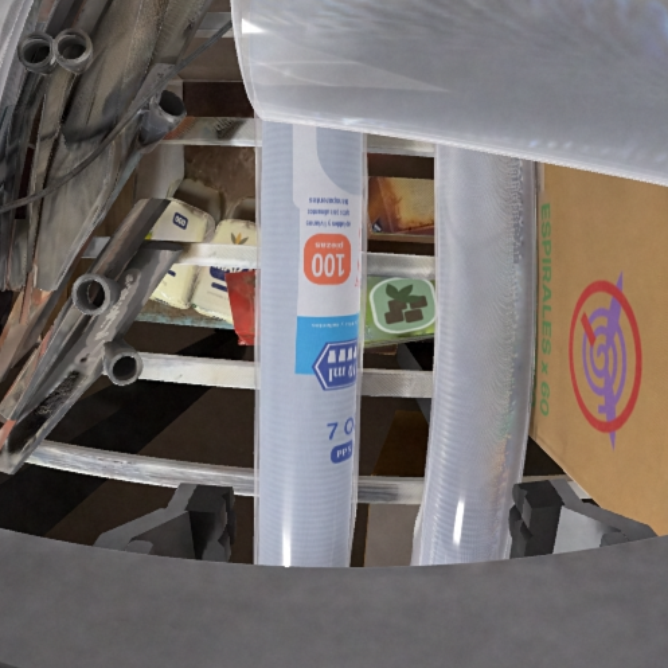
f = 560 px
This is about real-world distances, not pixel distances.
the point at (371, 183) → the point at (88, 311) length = 455 millimetres
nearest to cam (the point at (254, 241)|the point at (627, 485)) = the point at (627, 485)
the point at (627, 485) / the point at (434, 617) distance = 207 millimetres
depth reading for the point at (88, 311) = 366 millimetres
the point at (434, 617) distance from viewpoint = 85 millimetres
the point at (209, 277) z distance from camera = 922 millimetres
